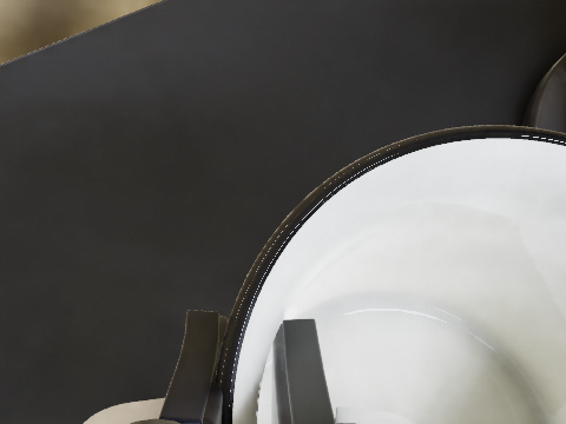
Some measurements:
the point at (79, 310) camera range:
10.0 inches
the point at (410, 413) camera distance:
7.6 inches
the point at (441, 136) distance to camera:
5.2 inches
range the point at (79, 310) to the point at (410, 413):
4.4 inches
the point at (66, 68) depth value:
11.0 inches
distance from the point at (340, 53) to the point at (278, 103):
1.3 inches
